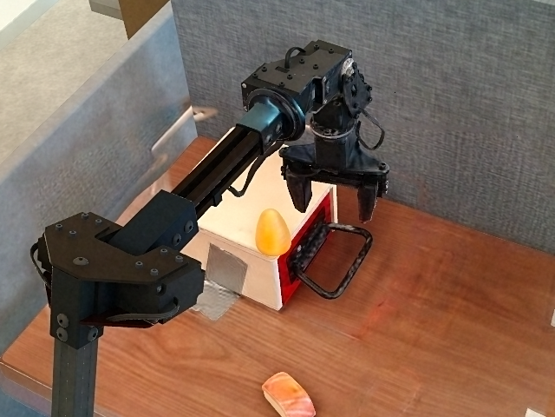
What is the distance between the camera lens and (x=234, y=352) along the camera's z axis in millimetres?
968

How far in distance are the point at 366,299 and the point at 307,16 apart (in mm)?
305

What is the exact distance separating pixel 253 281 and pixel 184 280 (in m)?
0.410

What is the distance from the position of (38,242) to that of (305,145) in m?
0.318

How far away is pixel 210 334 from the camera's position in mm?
986

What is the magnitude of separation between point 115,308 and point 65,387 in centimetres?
6.3

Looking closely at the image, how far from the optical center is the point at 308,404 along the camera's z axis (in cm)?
90.0

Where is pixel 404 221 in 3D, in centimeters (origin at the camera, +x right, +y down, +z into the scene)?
(14.5, 1.4, 107.0)

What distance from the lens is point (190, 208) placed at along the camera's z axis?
63.0 cm

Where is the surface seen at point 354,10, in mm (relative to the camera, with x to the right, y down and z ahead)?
(77, -197, 936)

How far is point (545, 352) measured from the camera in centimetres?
93.8

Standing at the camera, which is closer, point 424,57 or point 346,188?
point 424,57

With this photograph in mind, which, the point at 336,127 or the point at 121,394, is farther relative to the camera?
the point at 121,394

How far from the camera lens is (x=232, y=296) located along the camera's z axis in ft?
3.337

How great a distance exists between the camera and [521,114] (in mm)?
917

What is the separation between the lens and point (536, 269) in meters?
1.008

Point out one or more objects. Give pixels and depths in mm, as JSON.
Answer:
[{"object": "drawer", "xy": [303, 248], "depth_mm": 990}]

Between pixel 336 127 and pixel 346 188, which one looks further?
pixel 346 188
